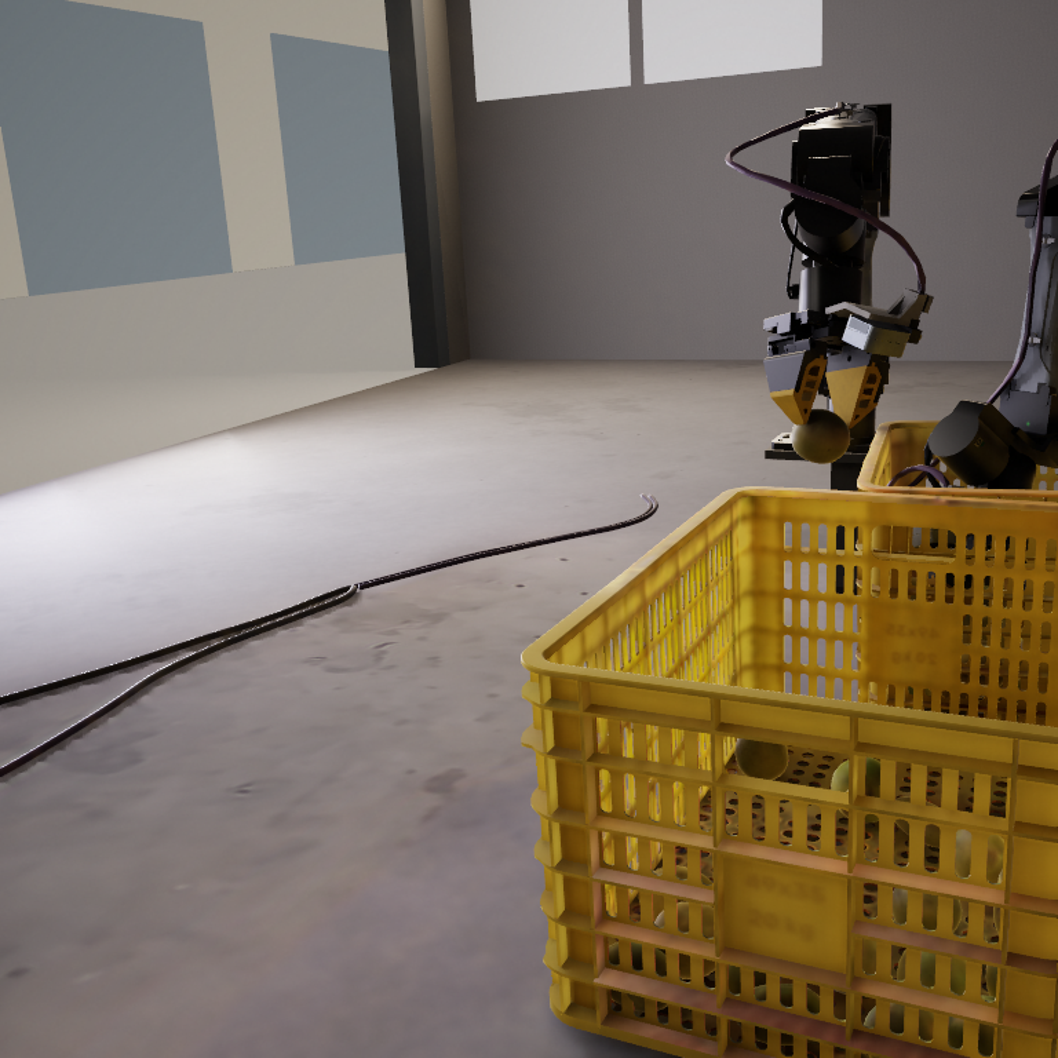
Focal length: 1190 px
Is the fruit at pixel <824, 437>'s width under 3 cm? Return a boolean.
Answer:
false
The yellow crate at pixel <584, 907> — depth? Reply in plain English.
Answer:
Its depth is about 78.0 cm.
depth from camera for the fruit at pixel <824, 437>
Reply in plain English.
Answer:
Roughly 107.3 cm from the viewpoint.
